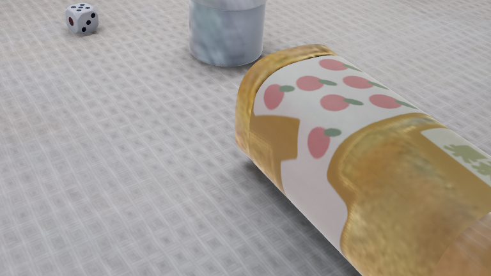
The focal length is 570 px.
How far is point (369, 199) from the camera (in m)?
0.20
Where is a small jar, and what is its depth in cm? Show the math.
Position in the image: (231, 29)
Edge pixels: (188, 32), (263, 35)
Apparent span = √((263 - 188)² + (35 - 32)²) = 75 px
Actual span ≈ 4.8 cm
Depth = focal length × actual span / apparent span = 570 × 4.8 / 75 = 36.5 cm
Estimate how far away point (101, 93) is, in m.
0.33
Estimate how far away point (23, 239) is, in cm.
23.5
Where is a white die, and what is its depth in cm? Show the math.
Position in the image: (78, 23)
Edge pixels: (65, 20), (97, 16)
Apparent span = √((97 - 65)² + (20 - 16)²) = 32 px
Actual span ≈ 2.2 cm
Depth = focal length × actual span / apparent span = 570 × 2.2 / 32 = 39.2 cm
